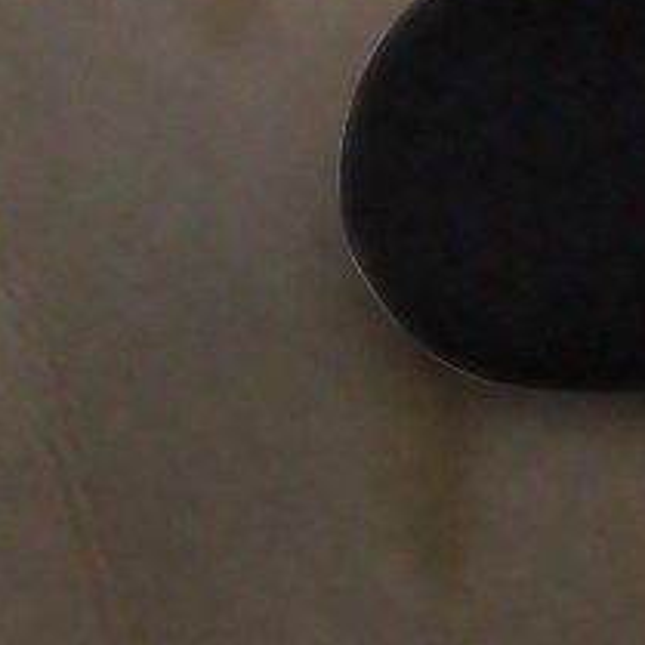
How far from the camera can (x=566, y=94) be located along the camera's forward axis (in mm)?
527

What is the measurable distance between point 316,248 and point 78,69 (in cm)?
3.9

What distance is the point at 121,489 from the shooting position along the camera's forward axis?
0.519 meters

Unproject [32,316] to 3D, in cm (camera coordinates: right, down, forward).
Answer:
(-2.8, -0.1, 54.0)

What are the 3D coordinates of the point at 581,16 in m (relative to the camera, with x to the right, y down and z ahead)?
(0.025, -0.029, 0.532)

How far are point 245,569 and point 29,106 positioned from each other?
0.258 feet

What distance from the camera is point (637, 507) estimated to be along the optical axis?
0.521 metres

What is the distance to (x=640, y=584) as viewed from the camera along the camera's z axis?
0.512m

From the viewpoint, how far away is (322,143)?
568 mm

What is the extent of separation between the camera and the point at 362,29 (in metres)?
0.586

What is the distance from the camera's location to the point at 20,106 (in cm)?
57.0

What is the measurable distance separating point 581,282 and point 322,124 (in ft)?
0.189

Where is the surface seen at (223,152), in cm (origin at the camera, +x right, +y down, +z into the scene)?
(-1.0, -1.7, 56.6)

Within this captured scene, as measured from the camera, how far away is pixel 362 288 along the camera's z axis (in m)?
0.548

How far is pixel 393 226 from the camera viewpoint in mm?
529
